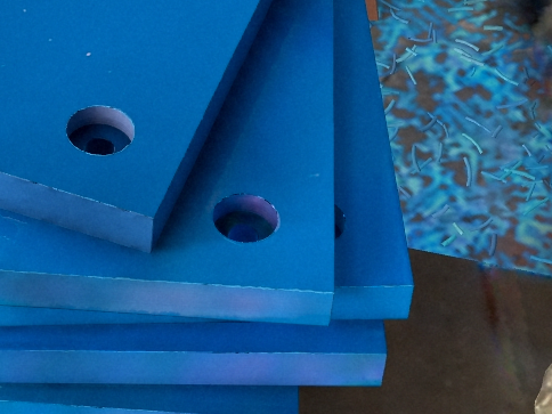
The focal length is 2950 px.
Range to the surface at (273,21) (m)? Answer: Depth: 1.91 m.
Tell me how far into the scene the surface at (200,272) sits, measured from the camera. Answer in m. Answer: 1.76 m, roughly.
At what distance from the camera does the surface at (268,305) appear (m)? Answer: About 1.76 m from the camera.
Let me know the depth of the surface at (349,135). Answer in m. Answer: Approximately 1.89 m.
